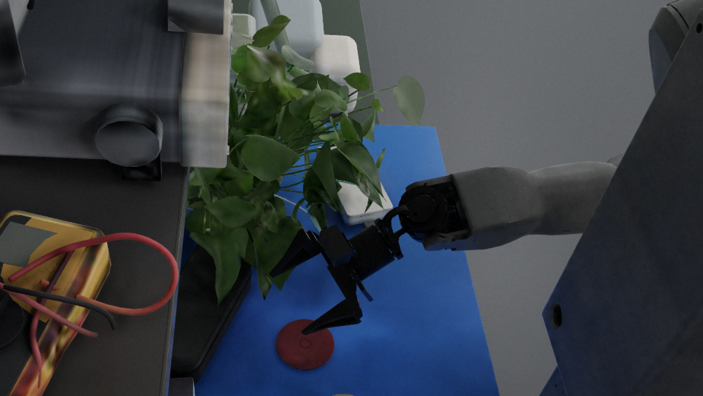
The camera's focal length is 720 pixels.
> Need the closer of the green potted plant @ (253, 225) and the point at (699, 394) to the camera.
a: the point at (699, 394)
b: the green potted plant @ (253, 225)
a: the point at (699, 394)
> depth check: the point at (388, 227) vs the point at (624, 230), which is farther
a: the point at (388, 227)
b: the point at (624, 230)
a: the point at (388, 227)
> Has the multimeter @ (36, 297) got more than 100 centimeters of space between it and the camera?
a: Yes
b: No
b: No
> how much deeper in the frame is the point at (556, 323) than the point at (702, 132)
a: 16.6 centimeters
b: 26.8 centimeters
b: 26.8 centimeters
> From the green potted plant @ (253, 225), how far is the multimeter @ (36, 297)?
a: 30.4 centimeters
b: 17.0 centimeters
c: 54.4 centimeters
c: 54.4 centimeters
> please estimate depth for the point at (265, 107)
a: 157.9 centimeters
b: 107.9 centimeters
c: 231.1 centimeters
b: 107.9 centimeters
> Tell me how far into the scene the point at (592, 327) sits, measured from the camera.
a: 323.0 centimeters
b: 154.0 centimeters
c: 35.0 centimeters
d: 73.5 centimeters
d: 73.5 centimeters
